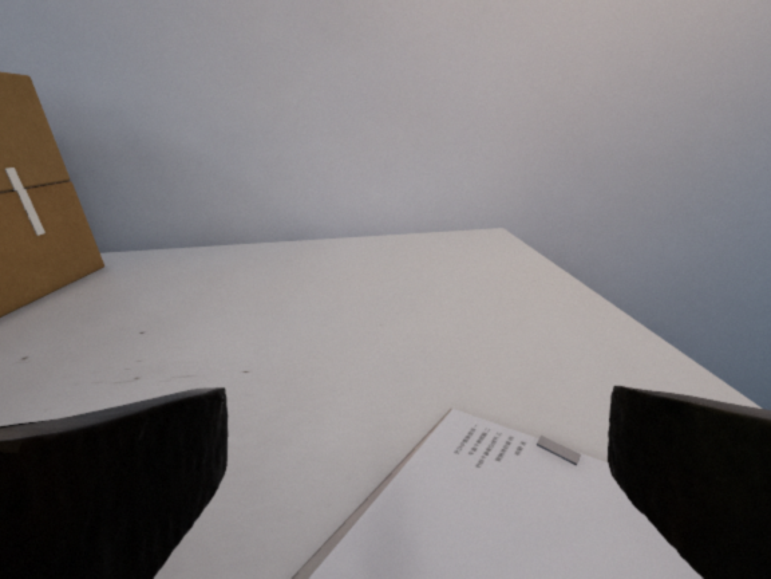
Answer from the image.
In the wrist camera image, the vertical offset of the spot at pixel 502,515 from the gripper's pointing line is 0.093 meters down.
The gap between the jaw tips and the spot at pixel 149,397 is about 0.306 meters.
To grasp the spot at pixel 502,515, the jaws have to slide right.
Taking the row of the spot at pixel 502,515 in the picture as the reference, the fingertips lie above it.
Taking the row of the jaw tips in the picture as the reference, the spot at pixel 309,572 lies below it.
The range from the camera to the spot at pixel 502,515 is 0.198 meters.
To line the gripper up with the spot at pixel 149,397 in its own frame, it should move 0.209 meters left and 0.066 meters down.
